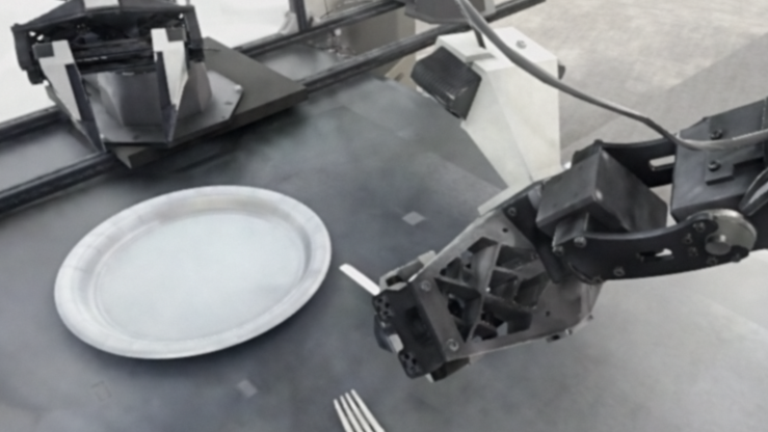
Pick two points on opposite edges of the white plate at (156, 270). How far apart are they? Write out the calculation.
Actual size ≈ 25.9 cm
Opposite edges: (56, 302), (329, 241)
Size in the image = √((329 − 56)² + (302 − 241)²) = 280 px
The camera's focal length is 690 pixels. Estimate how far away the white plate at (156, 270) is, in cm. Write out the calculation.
Distance from the camera = focal length × actual size ÷ size in the image = 690 × 25.9 ÷ 280 = 63.8 cm
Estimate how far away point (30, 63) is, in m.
0.561
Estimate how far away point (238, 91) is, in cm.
92.4
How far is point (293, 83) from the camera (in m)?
0.957
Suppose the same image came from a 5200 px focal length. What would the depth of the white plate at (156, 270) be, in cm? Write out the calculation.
Distance from the camera = focal length × actual size ÷ size in the image = 5200 × 25.9 ÷ 280 = 481.0 cm
